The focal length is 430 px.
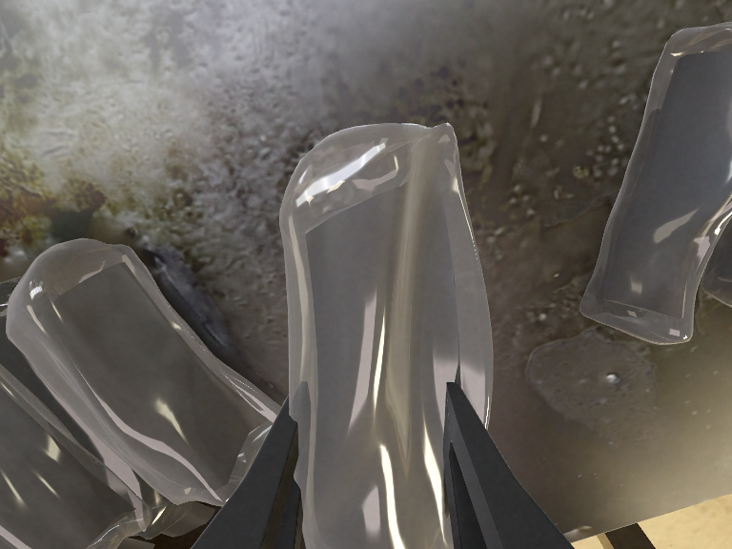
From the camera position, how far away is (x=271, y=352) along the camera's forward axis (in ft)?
0.83

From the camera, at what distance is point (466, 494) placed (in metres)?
0.11

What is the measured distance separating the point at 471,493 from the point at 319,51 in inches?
7.81

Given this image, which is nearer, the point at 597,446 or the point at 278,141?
the point at 278,141

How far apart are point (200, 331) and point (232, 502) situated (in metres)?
0.18

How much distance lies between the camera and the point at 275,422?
0.10 meters

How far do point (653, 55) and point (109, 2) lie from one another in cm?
26.2

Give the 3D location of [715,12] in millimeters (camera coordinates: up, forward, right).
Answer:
(124, 201, 165)

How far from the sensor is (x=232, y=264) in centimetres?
23.7

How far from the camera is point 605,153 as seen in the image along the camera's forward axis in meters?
0.22

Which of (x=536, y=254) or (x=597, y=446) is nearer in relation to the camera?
(x=536, y=254)

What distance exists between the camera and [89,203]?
22.8 cm

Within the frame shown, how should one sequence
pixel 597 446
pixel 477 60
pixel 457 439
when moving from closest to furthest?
pixel 457 439
pixel 477 60
pixel 597 446

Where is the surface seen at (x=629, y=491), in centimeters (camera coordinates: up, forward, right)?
(-14.3, 28.0, 17.4)

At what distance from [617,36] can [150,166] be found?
0.790 feet

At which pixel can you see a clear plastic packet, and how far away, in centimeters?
(191, 426), 20.7 centimeters

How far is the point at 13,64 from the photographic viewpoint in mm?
209

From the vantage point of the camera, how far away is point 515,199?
22.6 centimetres
